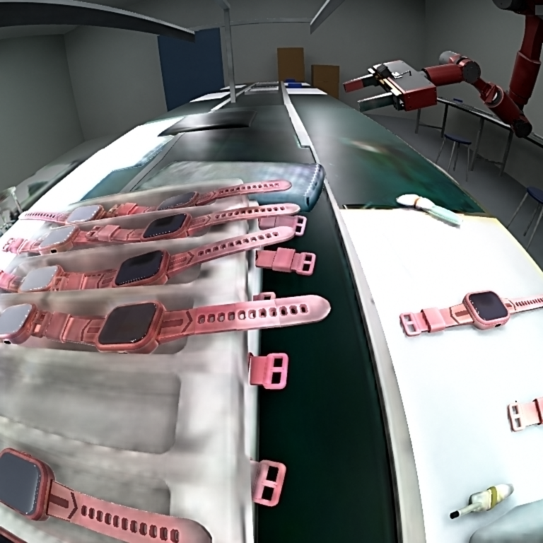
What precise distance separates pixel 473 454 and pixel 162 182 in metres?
0.549

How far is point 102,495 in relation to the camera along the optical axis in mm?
101

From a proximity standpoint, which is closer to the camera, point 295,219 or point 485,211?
point 295,219

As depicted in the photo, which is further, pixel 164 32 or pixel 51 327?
pixel 164 32

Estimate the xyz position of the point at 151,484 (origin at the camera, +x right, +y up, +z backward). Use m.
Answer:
(-0.063, -0.112, -0.107)

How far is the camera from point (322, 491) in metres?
0.131

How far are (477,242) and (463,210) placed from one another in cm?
10.7

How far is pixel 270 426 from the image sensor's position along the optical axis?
167 millimetres

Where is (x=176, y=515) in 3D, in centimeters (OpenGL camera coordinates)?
(-4.2, -10.8, -8.5)

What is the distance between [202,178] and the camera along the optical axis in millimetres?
451

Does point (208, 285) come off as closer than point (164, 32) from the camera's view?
Yes

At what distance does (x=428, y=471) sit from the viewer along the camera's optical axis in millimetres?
135

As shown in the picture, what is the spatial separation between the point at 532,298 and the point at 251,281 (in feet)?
1.104

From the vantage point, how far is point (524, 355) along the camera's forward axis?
187mm

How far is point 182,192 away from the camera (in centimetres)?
33.0

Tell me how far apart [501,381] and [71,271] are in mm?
432

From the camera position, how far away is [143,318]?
17.1cm
